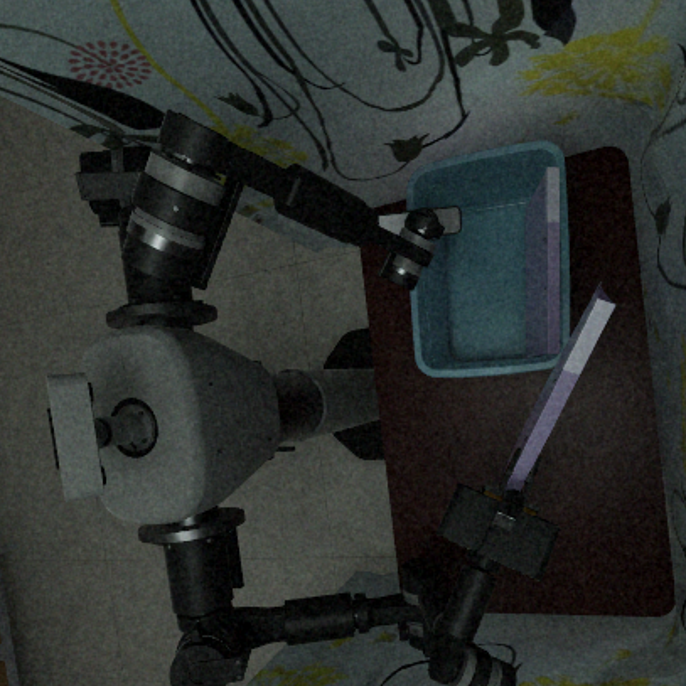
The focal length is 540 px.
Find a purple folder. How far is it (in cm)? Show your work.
Position in the image: (538, 268)
Edges: (541, 179), (541, 355)
Size in pixels = 355 - 179 = 176 px
Physical size: about 32.0 cm
Depth = focal length * physical size / size in pixels = 540 * 32.0 / 176 = 98.2 cm
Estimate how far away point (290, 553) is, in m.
2.308
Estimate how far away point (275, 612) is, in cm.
102.0
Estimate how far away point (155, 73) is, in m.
0.730
